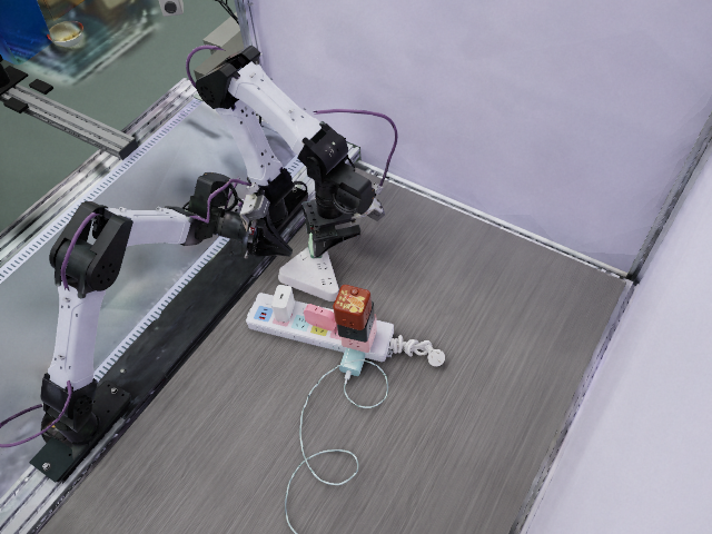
How far into the scene is the dark red cube adapter located at (356, 317), counting from the camera? Use centimetres. Roughly is fine. Number only.
Answer:
115
Estimate the camera's range to the surface at (308, 293). Use centimetres. Roughly is fine. Number only.
Answer:
140
How far does the white usb charger located at (283, 303) lie from the point of view of this shot? Use centimetres. Roughly is fine. Number only.
Answer:
130
Can you tell me whether the surface at (572, 250) or the flat pink adapter located at (310, 315) is closer to the camera?
Answer:
flat pink adapter located at (310, 315)
Please report the distance between the lens and the long white power strip located at (260, 320). Use centimetres. Roughly is fine. Number only.
Answer:
135
Say how far the long white power strip located at (260, 320) is from the flat pink adapter located at (310, 315). Use centimetres. Roughly is fine. Number only.
Answer:
12
Determine whether the surface at (362, 227) or the surface at (120, 401) is closer to the camera.
Answer:
surface at (120, 401)
Ranking the surface at (295, 456) and the surface at (101, 141) by distance from the camera, which comes out farther?
Answer:
surface at (101, 141)
